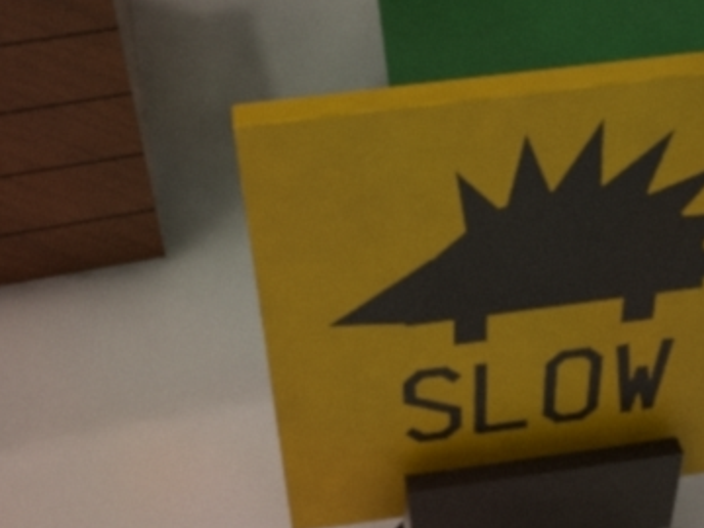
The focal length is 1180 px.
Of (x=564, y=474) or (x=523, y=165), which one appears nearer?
(x=523, y=165)

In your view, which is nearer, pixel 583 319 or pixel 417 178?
pixel 417 178

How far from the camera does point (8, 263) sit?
0.297m

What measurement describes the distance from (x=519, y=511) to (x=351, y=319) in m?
0.047

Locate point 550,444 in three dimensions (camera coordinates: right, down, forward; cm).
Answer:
(3.2, 2.9, 18.9)

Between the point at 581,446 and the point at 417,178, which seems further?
the point at 581,446

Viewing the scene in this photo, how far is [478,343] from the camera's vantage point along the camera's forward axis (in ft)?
0.565

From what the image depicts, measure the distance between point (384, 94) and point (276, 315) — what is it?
36mm

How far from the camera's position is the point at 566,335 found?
17.3cm

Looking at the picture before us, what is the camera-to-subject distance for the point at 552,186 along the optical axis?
155mm

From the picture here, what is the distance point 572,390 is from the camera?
181mm

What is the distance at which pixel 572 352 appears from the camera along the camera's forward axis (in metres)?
0.176

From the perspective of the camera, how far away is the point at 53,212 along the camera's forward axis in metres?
0.290

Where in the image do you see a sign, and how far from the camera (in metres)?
(399, 327), 0.168 metres

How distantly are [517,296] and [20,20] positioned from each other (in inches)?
5.64

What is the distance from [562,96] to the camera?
14.6cm

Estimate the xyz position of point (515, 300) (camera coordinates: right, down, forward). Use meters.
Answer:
(0.023, 0.005, 0.168)

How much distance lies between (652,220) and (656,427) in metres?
0.044
